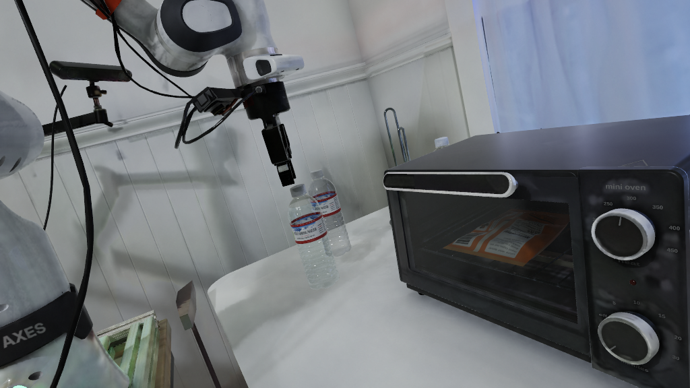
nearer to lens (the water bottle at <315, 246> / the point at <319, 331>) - The point at <319, 331>.
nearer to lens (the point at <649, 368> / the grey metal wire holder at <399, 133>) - The point at <649, 368>.
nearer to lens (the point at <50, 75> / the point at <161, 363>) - The point at <50, 75>.
